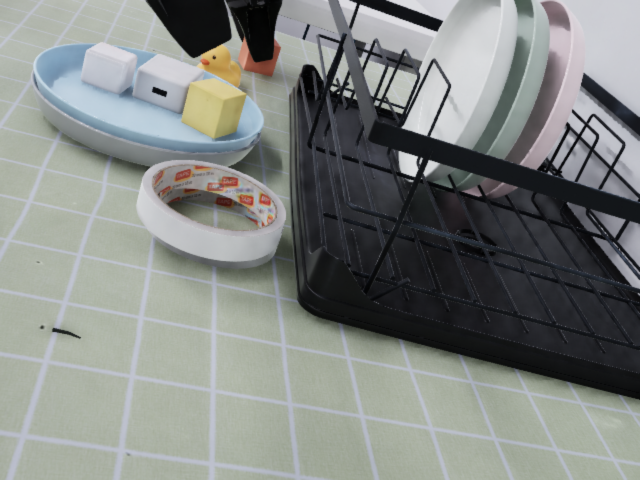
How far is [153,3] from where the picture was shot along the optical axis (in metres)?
0.318

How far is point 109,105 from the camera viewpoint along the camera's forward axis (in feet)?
1.933

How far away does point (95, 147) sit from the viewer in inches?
21.02

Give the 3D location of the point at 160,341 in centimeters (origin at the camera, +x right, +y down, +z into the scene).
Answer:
(-8.2, 5.2, 38.4)

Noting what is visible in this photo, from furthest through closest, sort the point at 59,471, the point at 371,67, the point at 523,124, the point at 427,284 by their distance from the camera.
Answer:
the point at 371,67
the point at 523,124
the point at 427,284
the point at 59,471

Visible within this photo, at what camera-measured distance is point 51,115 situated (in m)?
0.539

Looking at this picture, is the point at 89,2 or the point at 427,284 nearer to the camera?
the point at 427,284

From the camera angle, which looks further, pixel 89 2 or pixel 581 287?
pixel 89 2

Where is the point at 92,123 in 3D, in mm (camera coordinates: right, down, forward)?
(-160, -82, 524)

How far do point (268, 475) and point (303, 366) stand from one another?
0.279ft

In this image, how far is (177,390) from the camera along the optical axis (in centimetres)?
35.7

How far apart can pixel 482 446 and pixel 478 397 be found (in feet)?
0.139

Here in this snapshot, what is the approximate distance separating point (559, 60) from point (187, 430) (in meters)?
0.454

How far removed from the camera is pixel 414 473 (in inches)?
14.23

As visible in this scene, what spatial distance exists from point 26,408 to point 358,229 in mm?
289

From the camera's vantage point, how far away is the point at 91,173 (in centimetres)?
51.4

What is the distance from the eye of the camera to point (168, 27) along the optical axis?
1.080ft
